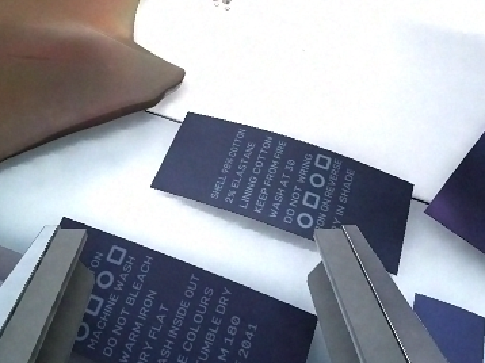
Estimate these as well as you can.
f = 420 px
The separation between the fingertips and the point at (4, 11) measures fifteen centimetres.
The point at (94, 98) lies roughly eight centimetres from the fingertips.
